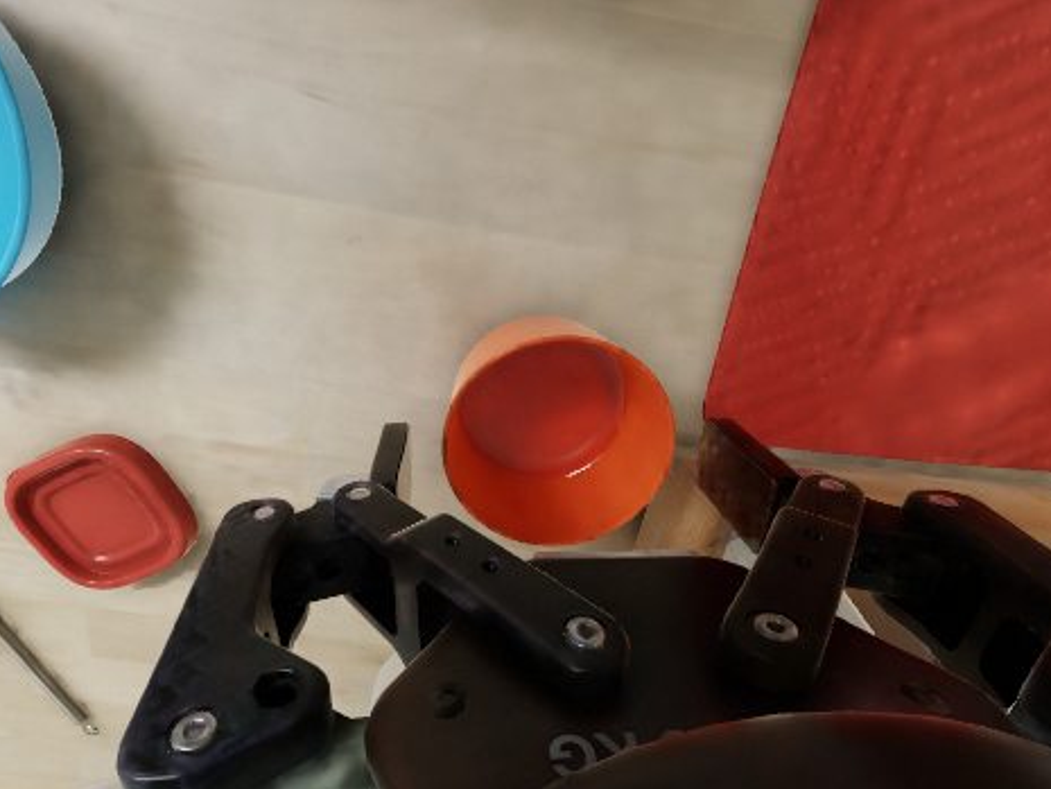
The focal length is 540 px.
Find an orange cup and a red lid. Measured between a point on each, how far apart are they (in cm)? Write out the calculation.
Orange cup: at (566, 455), depth ≈ 21.4 cm
Red lid: at (123, 498), depth ≈ 23.0 cm
Difference in the image plane ≈ 18.7 cm
Depth difference = 23.0 - 21.4 = 1.6 cm
Distance = √(difference in the image plane² + depth difference²) = √(18.7² + 1.6²) = 18.8 cm
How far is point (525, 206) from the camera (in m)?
0.19
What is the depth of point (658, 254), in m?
0.20
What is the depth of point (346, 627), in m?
0.27
